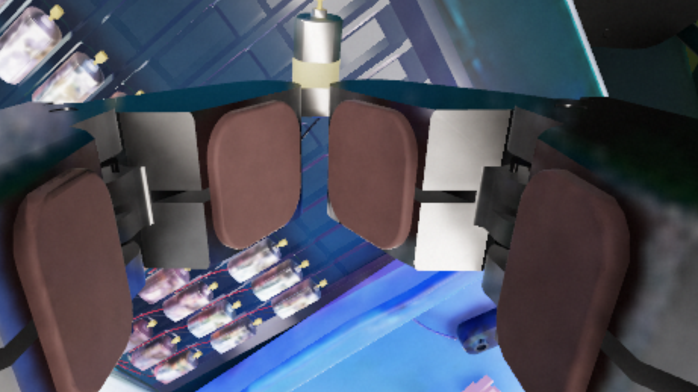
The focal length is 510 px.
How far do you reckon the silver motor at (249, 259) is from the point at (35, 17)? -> Straight line: 4.6 inches.
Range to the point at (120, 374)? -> It's 11.5 inches away.
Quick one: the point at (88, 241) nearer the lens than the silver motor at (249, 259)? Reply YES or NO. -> YES
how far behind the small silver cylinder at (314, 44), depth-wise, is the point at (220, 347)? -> About 4.6 inches further away.
